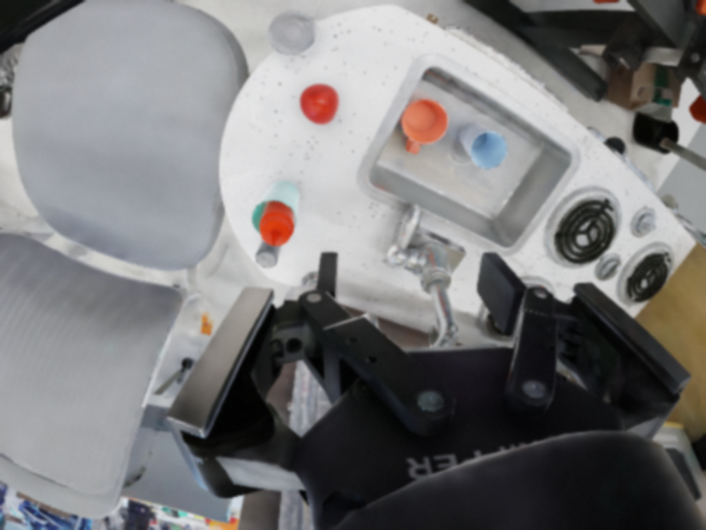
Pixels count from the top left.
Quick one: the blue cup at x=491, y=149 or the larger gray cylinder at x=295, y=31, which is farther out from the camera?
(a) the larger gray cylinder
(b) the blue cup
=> (b) the blue cup
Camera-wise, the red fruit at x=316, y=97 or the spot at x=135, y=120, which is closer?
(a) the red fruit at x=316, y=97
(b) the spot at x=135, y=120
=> (a) the red fruit at x=316, y=97
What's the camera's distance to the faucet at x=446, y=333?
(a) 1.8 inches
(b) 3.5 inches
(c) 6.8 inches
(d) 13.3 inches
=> (d) 13.3 inches
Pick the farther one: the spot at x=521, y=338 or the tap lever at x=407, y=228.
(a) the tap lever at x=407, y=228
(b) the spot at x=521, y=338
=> (a) the tap lever at x=407, y=228
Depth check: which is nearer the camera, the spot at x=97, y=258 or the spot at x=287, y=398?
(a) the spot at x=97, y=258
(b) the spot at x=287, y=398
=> (b) the spot at x=287, y=398
